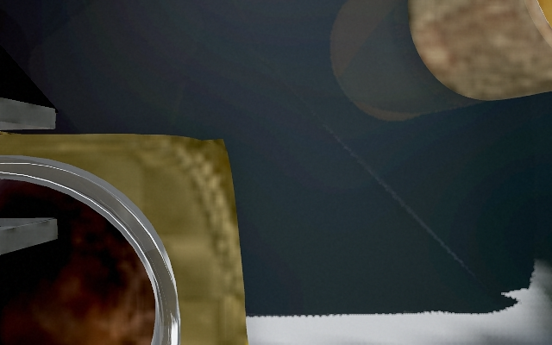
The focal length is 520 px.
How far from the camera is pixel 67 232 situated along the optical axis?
17.0 centimetres

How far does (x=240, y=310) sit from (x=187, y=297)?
0.02m

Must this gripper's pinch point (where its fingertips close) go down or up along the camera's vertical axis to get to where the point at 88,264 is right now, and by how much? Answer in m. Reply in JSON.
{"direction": "down", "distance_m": 0.029}

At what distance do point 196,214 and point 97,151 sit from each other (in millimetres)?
43

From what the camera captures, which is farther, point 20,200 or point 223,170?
point 223,170

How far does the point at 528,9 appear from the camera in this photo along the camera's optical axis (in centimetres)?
18.6

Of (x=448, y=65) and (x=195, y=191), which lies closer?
(x=195, y=191)

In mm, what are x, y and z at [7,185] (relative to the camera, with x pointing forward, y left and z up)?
(171, 88, -4)

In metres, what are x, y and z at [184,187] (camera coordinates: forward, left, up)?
(0.199, 0.035, -0.006)

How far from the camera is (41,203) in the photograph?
0.560 ft

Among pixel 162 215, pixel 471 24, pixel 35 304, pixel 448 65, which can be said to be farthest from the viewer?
pixel 448 65

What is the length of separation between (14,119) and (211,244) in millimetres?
87

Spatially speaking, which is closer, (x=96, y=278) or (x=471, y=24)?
(x=96, y=278)

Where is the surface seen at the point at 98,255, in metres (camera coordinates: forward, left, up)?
(0.172, 0.059, -0.028)

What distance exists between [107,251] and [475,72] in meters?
0.17

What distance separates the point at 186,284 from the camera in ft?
0.63

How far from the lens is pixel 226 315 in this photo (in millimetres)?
199

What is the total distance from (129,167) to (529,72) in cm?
16.4

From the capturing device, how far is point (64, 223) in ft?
0.56

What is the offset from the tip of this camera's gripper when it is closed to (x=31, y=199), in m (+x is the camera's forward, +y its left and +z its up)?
(0.013, 0.001, -0.008)

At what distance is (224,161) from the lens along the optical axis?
21.5cm

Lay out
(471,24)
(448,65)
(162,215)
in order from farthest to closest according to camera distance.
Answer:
(448,65) > (471,24) > (162,215)

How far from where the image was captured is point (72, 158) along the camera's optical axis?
7.44 inches

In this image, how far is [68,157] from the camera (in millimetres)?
189

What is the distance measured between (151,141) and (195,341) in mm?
78

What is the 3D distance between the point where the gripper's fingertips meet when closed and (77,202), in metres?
0.03

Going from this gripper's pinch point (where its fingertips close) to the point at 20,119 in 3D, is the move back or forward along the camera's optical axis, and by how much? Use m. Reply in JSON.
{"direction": "back", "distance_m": 0.019}
